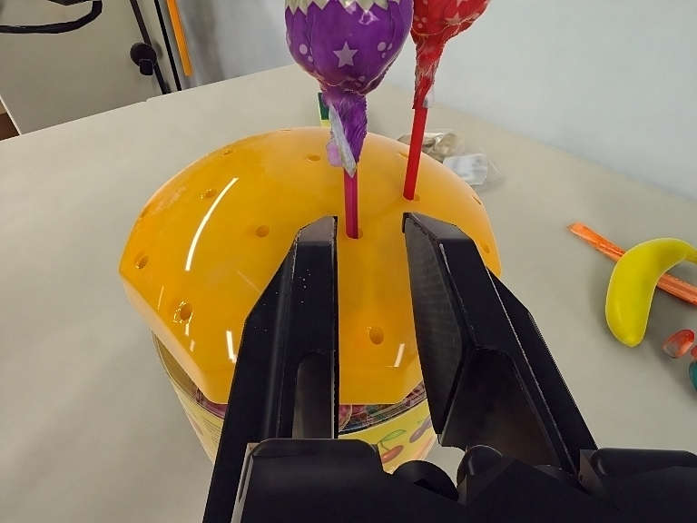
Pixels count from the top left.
Operator: Do you need to move left to be aligned with the red lollipop at x=431, y=43?
Robot: no
Operator: If we only count the gripper's forward direction, how far is the red lollipop at x=431, y=43 from the fingertips? Reply in plain English.
Robot: 3 cm from the fingertips.
Operator: How much further along its pointing direction must the tool tip go to reach the level of the spot at pixel x=578, y=390? Reply in plain English.
Robot: 10 cm forward.
Operator: What forward advance puts the fingertips level with the yellow banana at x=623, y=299? Reply in plain English.
Robot: 17 cm ahead.
Operator: From the fingertips, how far forward (along the gripper axis) is the spot at pixel x=440, y=461? Reply in plain English.
Robot: 5 cm forward.
Operator: to reach the yellow banana do the jaws go right?
Robot: yes
